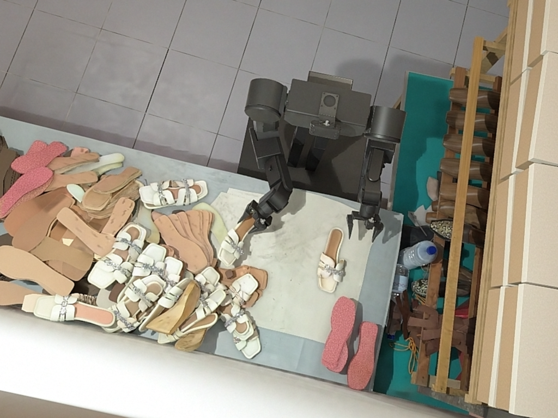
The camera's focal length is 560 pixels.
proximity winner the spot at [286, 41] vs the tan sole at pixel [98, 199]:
the tan sole at pixel [98, 199]
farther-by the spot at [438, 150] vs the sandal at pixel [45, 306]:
0.69 m
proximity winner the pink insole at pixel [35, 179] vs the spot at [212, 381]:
the spot at [212, 381]
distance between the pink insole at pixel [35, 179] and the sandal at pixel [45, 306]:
0.47 m
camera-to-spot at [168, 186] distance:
2.18 m
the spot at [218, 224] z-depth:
2.15 m
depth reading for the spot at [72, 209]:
1.94 m
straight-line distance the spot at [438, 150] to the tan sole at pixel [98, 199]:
1.43 m
